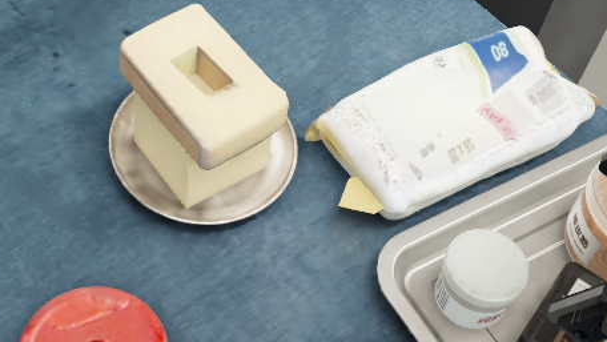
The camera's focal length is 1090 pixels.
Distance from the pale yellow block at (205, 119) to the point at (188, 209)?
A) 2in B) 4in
B) 4in

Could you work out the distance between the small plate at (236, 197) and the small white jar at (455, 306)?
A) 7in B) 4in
A) 7in

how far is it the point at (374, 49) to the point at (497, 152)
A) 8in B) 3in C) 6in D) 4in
C) 6in

